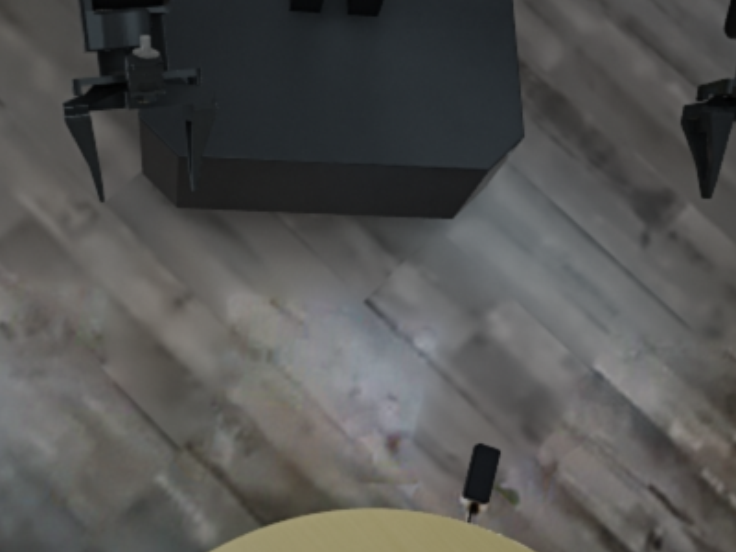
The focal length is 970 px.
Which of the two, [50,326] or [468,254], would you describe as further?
[468,254]

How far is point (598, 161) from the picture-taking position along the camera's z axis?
1867mm

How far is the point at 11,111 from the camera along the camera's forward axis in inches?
65.83

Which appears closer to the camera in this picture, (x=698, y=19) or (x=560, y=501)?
(x=560, y=501)

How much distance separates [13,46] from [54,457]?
74.7cm

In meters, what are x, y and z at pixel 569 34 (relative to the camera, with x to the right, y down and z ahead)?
(0.394, -0.476, 1.945)

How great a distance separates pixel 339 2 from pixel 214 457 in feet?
2.510

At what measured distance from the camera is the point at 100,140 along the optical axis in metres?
1.687

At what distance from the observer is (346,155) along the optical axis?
58.64 inches

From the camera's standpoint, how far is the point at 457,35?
5.230 ft

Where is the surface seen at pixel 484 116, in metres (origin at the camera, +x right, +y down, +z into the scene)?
(0.184, -0.252, 1.557)

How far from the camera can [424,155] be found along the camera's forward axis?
4.970ft

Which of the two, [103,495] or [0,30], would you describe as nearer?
[103,495]

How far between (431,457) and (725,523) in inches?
20.39

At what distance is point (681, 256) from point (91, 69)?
1137mm

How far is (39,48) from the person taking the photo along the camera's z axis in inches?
67.69

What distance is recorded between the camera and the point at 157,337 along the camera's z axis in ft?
5.244
